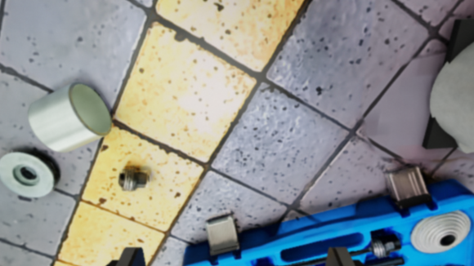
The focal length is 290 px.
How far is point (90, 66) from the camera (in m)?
0.367
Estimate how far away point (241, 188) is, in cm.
45.7
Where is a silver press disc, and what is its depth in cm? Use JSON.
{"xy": [11, 175], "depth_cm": 41.6}
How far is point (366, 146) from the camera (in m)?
0.427
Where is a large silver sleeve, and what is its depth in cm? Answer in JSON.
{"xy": [63, 128], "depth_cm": 33.0}
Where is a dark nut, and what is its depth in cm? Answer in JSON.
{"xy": [142, 178], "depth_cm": 41.7}
